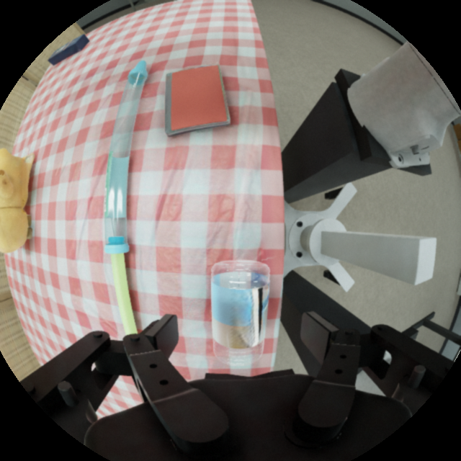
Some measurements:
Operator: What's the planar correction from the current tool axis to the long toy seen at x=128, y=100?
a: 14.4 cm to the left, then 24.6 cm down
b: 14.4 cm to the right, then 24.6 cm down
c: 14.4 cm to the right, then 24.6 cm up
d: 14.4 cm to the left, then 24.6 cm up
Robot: d
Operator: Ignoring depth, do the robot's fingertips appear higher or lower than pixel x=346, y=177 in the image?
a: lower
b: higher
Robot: a
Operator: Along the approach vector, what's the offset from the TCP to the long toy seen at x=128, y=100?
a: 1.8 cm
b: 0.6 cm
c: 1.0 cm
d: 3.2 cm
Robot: d
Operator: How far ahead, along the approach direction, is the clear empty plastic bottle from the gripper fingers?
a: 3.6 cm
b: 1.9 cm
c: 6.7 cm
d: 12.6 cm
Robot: a
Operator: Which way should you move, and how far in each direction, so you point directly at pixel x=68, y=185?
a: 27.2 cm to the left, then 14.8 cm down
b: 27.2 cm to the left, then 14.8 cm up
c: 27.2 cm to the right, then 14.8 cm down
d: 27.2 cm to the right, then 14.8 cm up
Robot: b
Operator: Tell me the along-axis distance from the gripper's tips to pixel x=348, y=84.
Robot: 2.8 cm
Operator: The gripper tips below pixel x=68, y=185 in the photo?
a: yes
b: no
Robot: a
